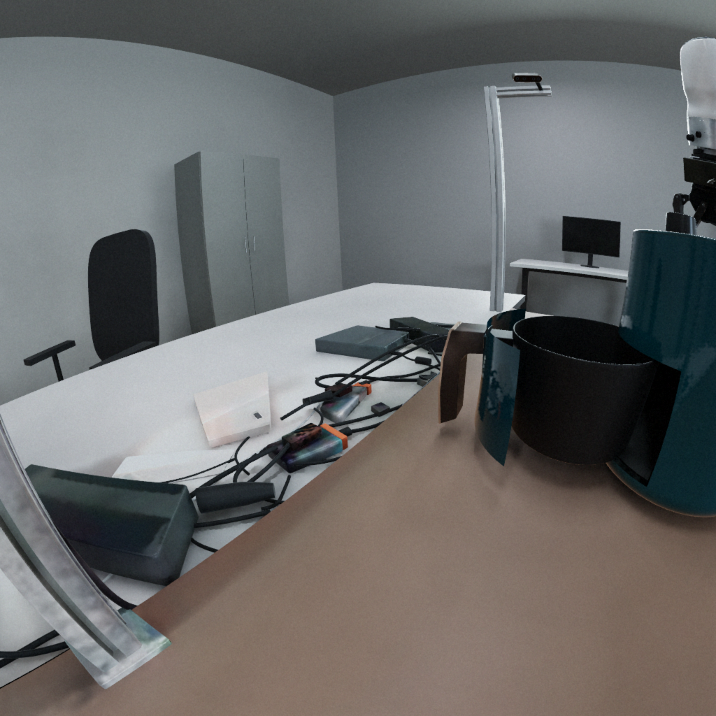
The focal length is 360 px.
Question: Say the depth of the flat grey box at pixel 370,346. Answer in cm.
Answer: 72.5 cm from the camera.

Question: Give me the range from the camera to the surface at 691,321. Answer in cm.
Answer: The surface at 691,321 sits about 19.9 cm away.

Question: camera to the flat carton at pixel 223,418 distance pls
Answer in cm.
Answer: Somewhere near 49.3 cm.

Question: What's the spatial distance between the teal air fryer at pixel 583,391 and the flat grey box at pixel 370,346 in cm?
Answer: Roughly 49.0 cm in a straight line.

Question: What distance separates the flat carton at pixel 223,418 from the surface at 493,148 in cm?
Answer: Somewhere around 107.1 cm.

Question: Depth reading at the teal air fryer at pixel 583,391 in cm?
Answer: 26.8 cm or so.

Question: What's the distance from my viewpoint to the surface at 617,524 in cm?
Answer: The depth is 24.9 cm.

